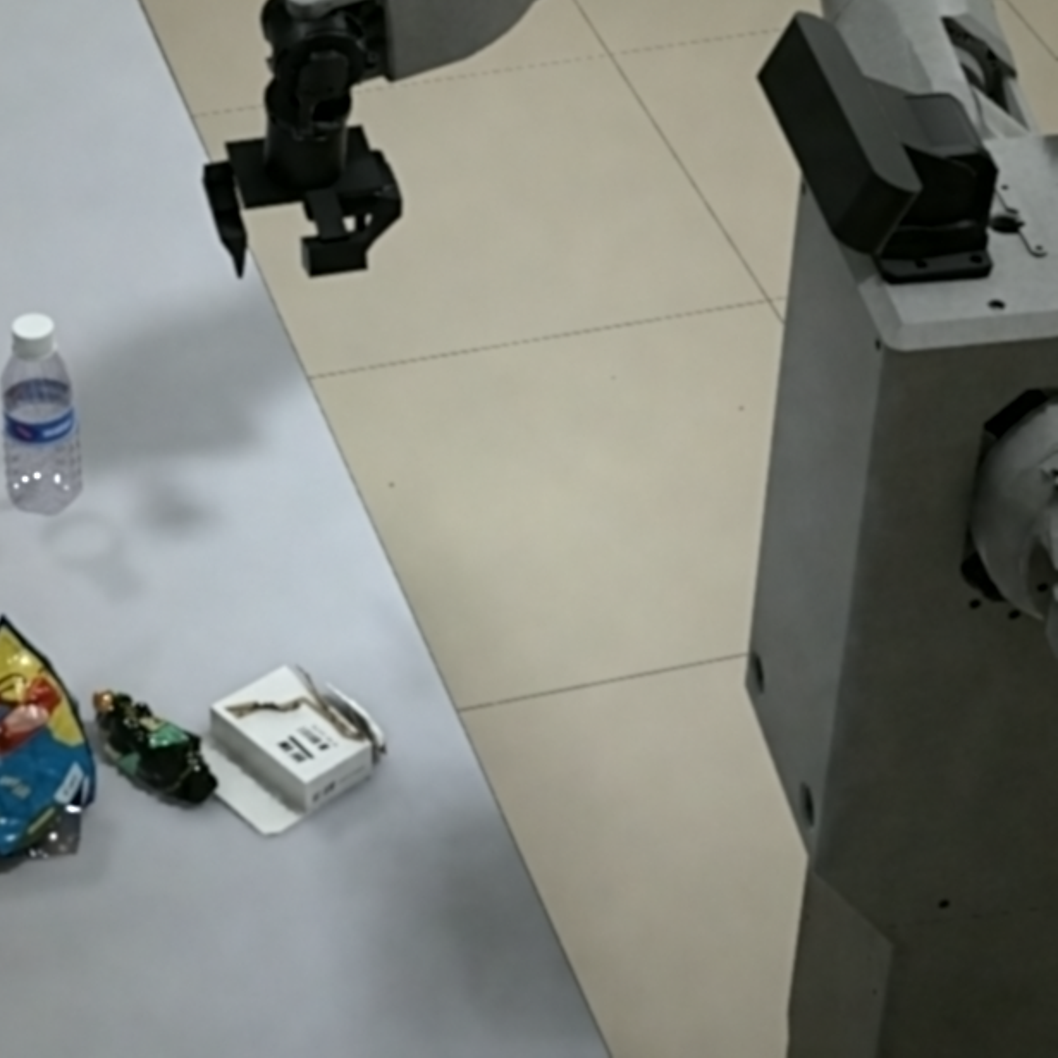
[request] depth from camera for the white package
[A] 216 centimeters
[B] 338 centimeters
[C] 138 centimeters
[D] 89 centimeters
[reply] A
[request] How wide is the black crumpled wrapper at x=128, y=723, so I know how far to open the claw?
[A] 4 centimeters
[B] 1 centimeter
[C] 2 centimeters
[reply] A
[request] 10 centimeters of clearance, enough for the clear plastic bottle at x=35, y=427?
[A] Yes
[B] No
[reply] A
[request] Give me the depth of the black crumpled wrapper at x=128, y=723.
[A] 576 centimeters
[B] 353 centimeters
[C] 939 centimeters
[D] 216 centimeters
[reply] D
